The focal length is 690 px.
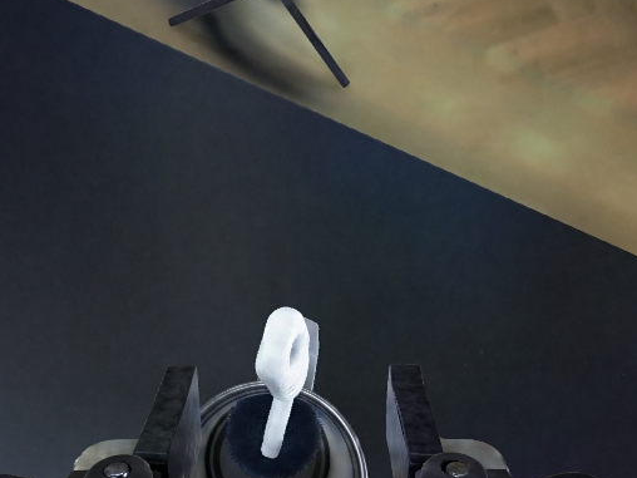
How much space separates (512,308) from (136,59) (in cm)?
36.7

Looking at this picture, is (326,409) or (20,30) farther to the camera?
(20,30)

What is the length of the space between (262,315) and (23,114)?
253mm

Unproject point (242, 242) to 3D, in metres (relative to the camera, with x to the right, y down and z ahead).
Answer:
(-0.060, 0.003, 0.542)

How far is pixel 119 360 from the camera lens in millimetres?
511

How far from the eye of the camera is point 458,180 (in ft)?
1.868

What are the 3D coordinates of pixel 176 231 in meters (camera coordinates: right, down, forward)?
(-0.112, -0.006, 0.541)

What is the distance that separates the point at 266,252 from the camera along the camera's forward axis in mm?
542

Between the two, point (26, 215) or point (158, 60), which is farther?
point (158, 60)

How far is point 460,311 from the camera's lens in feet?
1.771

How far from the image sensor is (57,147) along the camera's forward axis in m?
0.552

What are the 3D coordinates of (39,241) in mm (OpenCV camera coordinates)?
(-216, 2, 531)

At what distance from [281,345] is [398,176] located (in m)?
0.410

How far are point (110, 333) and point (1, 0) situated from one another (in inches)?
11.68

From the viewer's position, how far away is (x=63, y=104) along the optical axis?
1.845ft

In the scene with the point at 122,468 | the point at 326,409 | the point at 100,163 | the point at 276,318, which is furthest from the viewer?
the point at 100,163

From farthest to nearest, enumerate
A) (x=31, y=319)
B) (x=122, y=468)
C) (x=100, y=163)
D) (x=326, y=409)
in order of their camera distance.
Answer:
(x=100, y=163) → (x=31, y=319) → (x=326, y=409) → (x=122, y=468)

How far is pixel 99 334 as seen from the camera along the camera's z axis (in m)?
0.515

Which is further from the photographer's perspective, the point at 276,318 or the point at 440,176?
the point at 440,176

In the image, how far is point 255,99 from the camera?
0.575 m

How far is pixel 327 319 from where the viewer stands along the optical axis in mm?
531

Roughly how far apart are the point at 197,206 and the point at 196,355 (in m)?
0.118

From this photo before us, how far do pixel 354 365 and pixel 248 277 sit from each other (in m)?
0.106
